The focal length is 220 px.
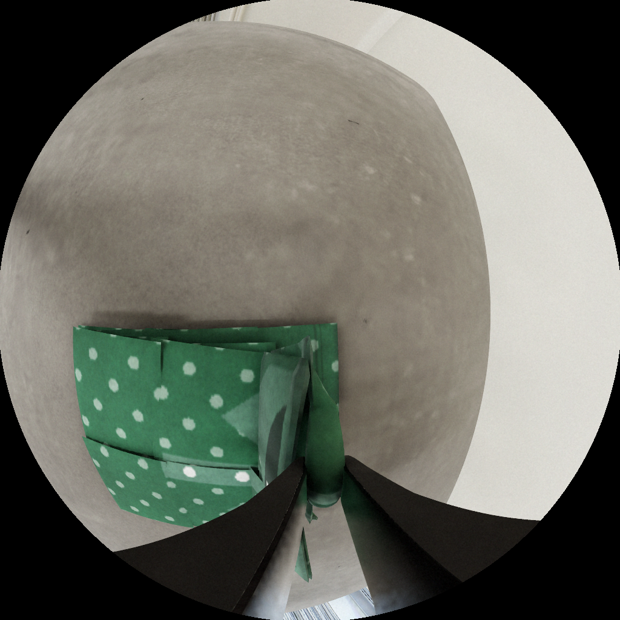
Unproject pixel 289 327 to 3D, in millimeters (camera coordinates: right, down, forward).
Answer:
(-14, 12, 148)

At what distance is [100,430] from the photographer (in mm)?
82

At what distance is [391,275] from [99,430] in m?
0.277

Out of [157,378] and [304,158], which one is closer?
[157,378]

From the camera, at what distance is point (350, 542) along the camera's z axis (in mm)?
183

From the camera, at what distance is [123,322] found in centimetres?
11.1

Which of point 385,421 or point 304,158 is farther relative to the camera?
point 385,421

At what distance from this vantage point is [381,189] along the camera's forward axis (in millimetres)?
190

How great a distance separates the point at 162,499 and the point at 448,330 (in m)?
0.335

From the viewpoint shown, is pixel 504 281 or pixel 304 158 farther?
pixel 504 281

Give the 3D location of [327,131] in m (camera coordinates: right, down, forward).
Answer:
(0.018, -0.185, 0.169)

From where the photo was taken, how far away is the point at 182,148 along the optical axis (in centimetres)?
12.1

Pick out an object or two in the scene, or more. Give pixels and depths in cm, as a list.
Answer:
- shirt (217, 403): 11.3 cm

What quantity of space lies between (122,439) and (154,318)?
93 millimetres

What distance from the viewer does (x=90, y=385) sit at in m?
0.084

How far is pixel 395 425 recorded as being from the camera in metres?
0.196

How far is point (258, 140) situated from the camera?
144 mm

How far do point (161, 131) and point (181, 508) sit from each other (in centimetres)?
31.6
